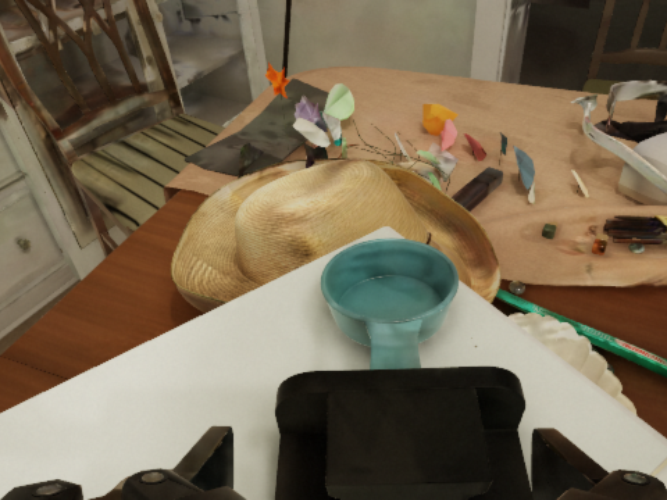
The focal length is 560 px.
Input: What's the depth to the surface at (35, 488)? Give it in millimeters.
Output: approx. 113 millimeters
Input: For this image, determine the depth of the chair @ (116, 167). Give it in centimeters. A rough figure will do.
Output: approx. 151 centimeters
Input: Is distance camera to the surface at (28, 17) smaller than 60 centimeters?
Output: no
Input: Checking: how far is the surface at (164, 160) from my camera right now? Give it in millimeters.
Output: approx. 1521 millimeters
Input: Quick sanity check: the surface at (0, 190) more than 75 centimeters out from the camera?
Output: yes
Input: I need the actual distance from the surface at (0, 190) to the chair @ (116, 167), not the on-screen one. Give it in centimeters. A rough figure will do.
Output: approx. 33 centimeters
